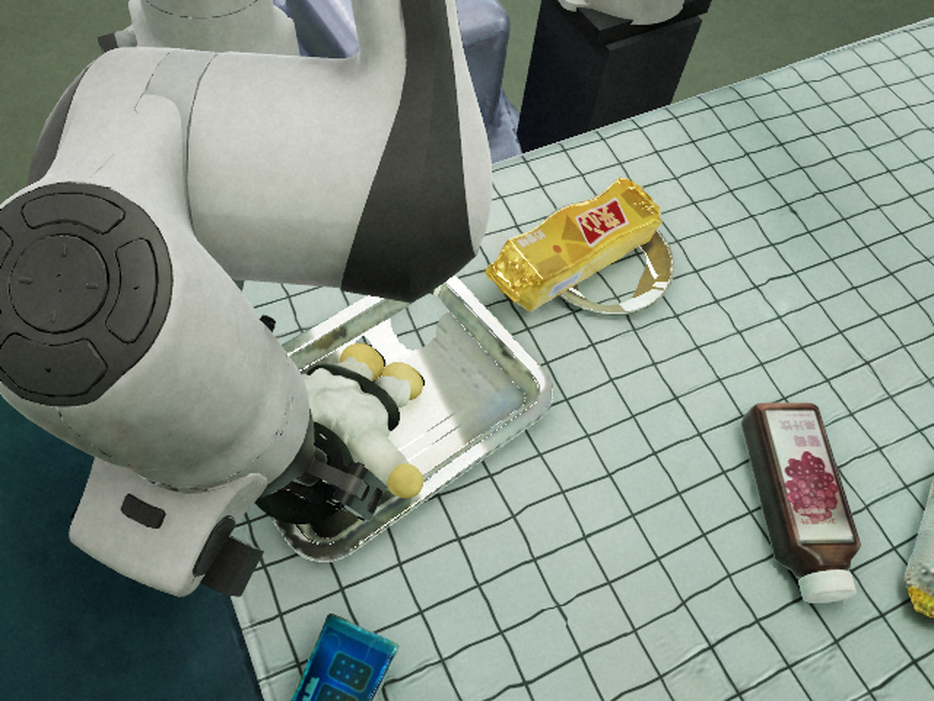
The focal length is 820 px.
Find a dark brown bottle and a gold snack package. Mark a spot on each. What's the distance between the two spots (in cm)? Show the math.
Dark brown bottle: pixel (825, 530), depth ≈ 61.1 cm
Gold snack package: pixel (618, 224), depth ≈ 73.4 cm
Gap across the image ≈ 28.1 cm
Depth gap = 73.4 − 61.1 = 12.3 cm
Distance = √(gap across the image² + depth gap²) = √(28.1² + 12.3²) = 30.7 cm
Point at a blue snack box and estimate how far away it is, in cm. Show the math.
Location: (349, 650)
Edges: (309, 655), (382, 687)
Size in pixels = √((382 − 309)² + (687 − 655)²) = 80 px
Physical size ≈ 5.1 cm
Distance from the camera = focal length × physical size / size in pixels = 820 × 5.1 / 80 = 52.3 cm
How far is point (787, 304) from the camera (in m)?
0.770
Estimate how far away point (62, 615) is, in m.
0.568
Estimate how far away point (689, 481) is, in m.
0.663
